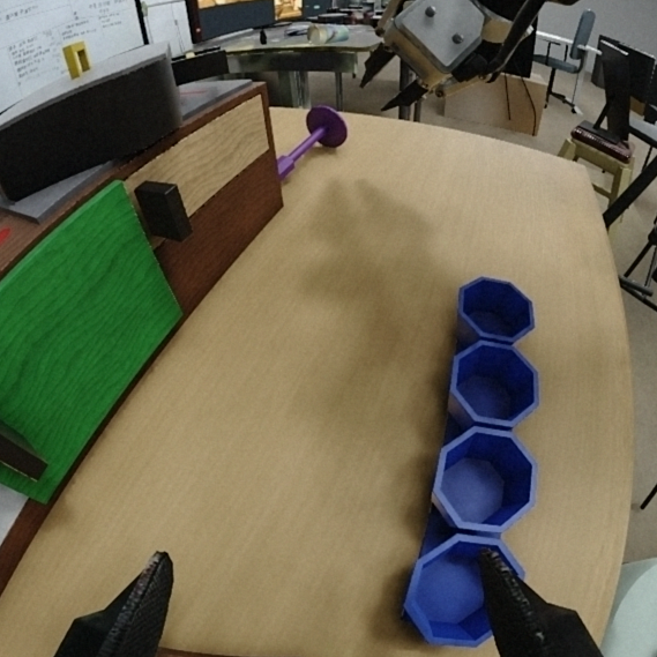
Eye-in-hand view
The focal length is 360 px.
> Can you tell how far the pusher near column 322, row 117 is from the camera (cm)? Answer in a sentence.
It's about 34 cm away.
> i need the depth for the blue container near column 476, row 513
I need it in cm. Tell me briefly.
Looks like 14 cm.
> From this vantage point, how far off is the lid near column 107, row 74 (cm)? Tell me briefly.
Roughly 11 cm from the viewpoint.
> the depth at the spot at column 281, row 136 (cm)? Answer in a sentence.
Its depth is about 40 cm.
> Which is the far one, the spot at column 241, row 464 or the spot at column 331, row 232? Tell me briefly.
The spot at column 331, row 232.
